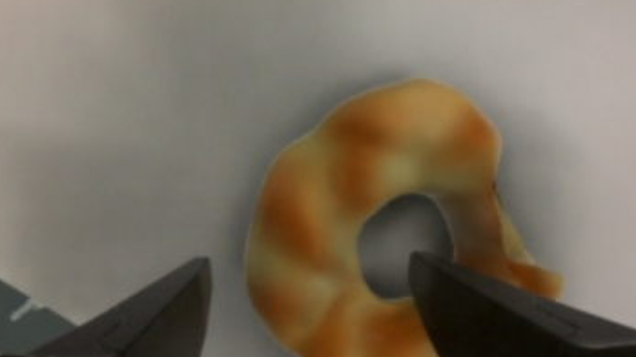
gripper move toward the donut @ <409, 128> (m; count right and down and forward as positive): 0.027, -0.040, 0.008
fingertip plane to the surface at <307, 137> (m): 0.017
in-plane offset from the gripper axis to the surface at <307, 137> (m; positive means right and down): 0.000, -0.036
